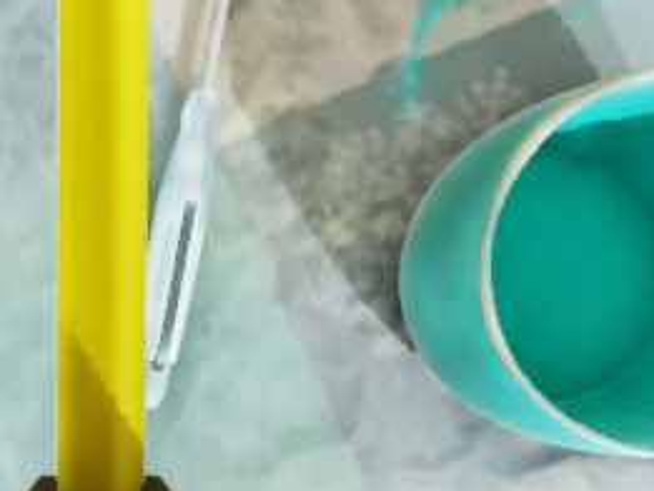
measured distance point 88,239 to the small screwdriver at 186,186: 86 mm
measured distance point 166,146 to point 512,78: 86 mm
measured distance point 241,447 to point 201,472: 12 mm
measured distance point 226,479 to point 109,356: 104 mm
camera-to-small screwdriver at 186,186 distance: 187 mm
